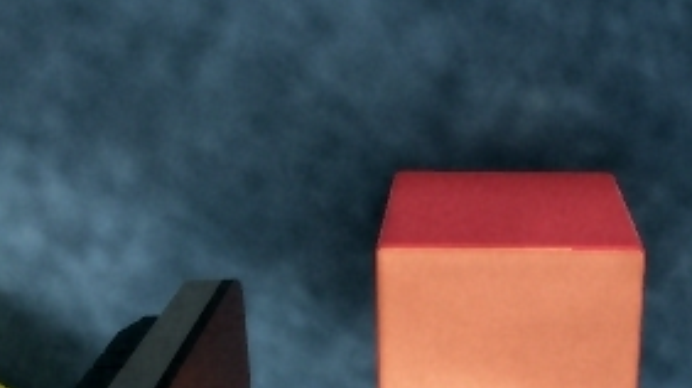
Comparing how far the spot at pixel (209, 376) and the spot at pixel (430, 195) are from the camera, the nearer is the spot at pixel (209, 376).
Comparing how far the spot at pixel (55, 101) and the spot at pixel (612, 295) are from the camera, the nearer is the spot at pixel (612, 295).
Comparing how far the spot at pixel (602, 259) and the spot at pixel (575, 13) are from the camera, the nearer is the spot at pixel (602, 259).
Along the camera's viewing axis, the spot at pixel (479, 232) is 14.7 centimetres out.
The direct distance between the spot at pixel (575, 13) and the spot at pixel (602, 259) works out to 4.5 centimetres.
